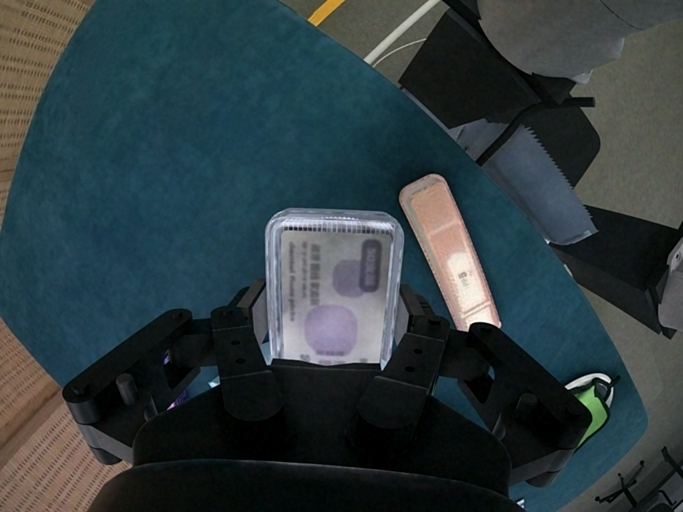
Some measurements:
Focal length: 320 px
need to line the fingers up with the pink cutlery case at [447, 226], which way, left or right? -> Right.
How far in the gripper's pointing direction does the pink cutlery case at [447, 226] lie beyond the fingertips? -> 5.9 inches.
